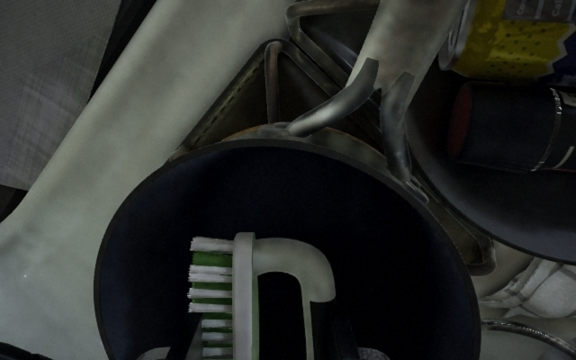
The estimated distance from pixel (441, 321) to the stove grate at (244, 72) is 19.5 centimetres.
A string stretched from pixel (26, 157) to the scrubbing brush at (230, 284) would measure 48.3 centimetres.
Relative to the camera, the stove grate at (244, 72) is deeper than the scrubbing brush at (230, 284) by 9.1 centimetres.
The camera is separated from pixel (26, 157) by 50.5 centimetres.
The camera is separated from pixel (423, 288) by 21.3 centimetres.
